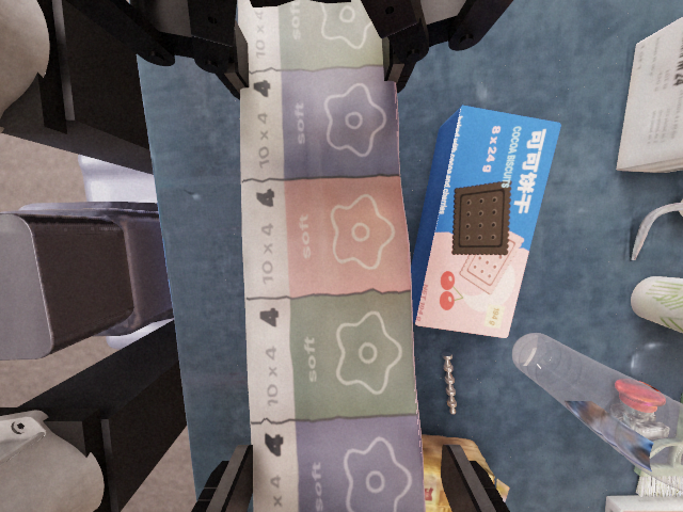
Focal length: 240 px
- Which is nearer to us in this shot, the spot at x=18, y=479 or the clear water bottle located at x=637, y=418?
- the clear water bottle located at x=637, y=418
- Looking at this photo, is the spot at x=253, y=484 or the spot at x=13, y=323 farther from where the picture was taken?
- the spot at x=13, y=323
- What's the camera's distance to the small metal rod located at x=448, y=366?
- approximately 28.6 cm
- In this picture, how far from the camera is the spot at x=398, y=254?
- approximately 10.9 cm
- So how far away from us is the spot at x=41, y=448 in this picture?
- approximately 27.3 cm
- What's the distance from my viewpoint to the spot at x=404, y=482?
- approximately 10.5 cm
